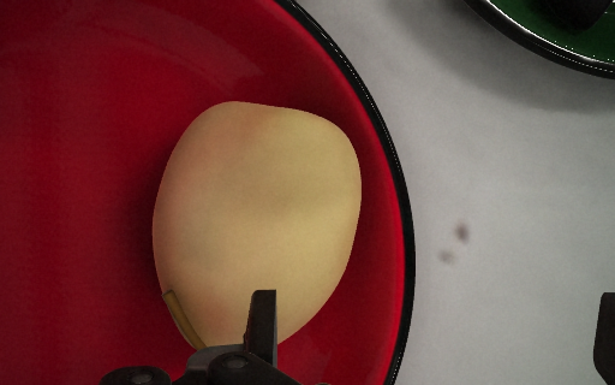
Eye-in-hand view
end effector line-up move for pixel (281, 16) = left by 4.4 centimetres; up by 7.7 centimetres
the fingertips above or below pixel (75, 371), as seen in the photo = above
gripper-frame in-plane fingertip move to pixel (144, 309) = left by 9.9 centimetres; down by 3.4 centimetres
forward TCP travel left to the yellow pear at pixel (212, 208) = 2.4 centimetres
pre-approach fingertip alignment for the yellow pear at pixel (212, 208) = left by 6.4 centimetres; up by 2.1 centimetres
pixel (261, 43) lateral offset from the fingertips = left by 5.2 centimetres
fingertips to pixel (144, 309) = 12.6 centimetres
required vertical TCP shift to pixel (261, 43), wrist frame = up by 6.7 centimetres
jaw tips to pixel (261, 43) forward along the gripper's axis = 8.3 centimetres
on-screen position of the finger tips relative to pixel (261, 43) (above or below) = below
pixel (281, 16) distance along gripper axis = 7.2 centimetres
